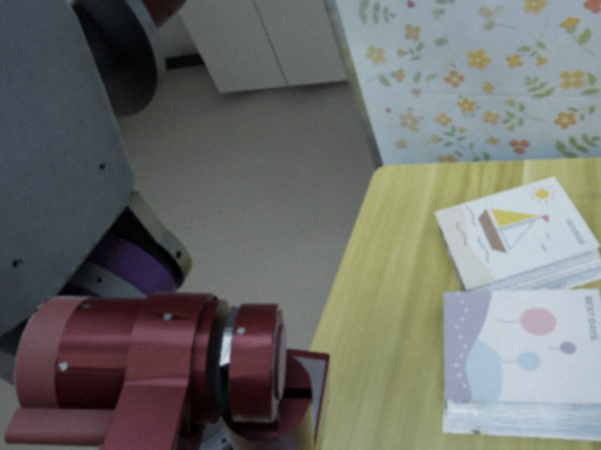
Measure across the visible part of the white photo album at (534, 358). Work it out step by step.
Physical size: about 15.9 cm
Edge pixels: (534, 290), (534, 438)
Apparent size = 438 - 290 = 148 px
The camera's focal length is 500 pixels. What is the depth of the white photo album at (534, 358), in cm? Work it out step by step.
Distance from the camera = focal length * physical size / apparent size = 500 * 15.9 / 148 = 53.7 cm
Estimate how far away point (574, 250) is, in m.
0.63
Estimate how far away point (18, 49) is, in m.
0.33
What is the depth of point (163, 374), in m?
0.20
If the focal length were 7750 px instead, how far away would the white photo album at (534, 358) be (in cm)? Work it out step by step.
Distance from the camera = focal length * physical size / apparent size = 7750 * 15.9 / 148 = 832.6 cm
